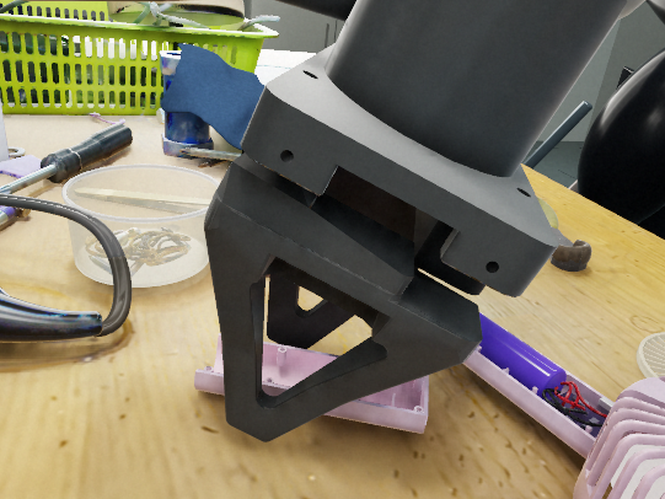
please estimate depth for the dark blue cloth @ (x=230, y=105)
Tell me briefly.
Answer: Somewhere near 381 mm.
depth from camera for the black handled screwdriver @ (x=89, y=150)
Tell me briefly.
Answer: Depth: 366 mm.
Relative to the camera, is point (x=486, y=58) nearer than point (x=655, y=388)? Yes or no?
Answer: yes
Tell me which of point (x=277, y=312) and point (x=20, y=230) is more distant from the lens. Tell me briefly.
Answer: Point (x=20, y=230), I'd say.
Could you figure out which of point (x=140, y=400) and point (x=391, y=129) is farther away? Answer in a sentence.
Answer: Point (x=140, y=400) sits farther back.
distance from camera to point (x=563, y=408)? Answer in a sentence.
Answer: It's about 187 mm away.
